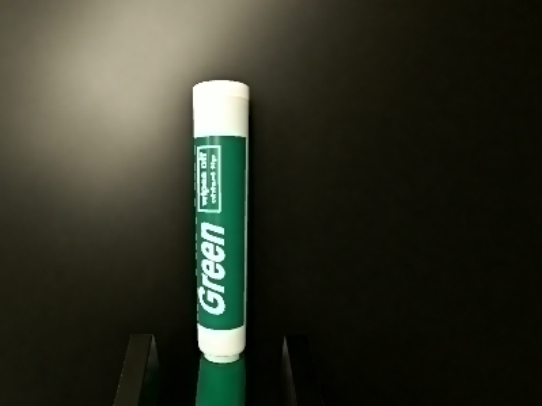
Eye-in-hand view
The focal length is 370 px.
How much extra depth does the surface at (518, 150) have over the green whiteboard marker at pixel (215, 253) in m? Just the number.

0.030

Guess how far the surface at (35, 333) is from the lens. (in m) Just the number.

0.131

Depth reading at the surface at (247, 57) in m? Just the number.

0.136

